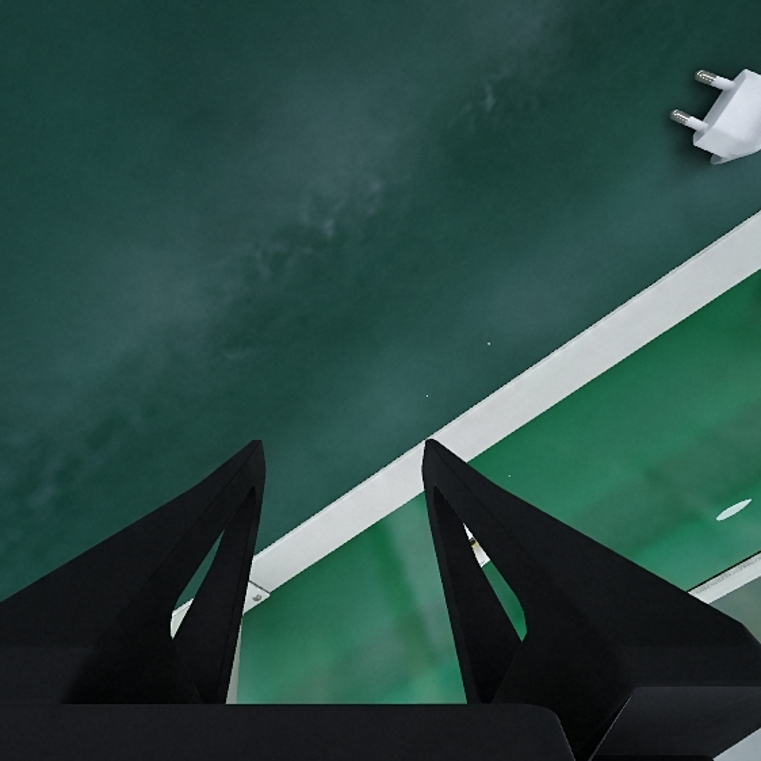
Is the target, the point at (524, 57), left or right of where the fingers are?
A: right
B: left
A
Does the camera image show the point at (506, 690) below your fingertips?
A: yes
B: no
A
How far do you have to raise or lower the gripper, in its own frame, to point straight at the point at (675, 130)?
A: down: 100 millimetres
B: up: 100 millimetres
B
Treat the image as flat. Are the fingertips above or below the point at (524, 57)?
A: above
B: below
B
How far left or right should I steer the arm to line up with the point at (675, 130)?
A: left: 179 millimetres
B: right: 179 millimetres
B
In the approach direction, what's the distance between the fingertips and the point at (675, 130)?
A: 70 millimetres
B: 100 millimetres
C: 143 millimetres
C
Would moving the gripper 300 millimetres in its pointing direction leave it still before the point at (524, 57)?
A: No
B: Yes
A
